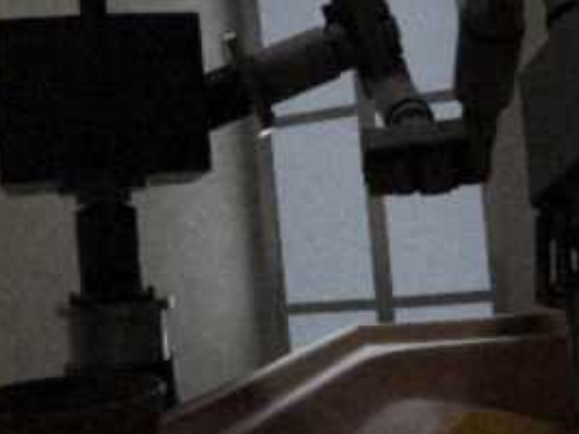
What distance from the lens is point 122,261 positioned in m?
0.905

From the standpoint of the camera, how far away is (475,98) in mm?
602

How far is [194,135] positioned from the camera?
0.906m

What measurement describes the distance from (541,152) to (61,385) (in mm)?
288

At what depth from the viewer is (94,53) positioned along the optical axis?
34.31 inches

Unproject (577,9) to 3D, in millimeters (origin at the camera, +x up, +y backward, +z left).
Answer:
(117, -372, -165)

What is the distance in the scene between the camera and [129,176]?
2.907ft

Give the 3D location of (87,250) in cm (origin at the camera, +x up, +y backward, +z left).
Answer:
(-4.4, -90.0, 26.1)

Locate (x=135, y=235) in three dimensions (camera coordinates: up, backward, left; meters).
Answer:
(-0.025, -0.930, 0.204)

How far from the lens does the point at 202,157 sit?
90.8 cm

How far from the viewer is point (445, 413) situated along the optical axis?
52.7cm

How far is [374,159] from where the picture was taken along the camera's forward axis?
68.7cm

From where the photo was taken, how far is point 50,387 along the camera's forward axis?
233mm
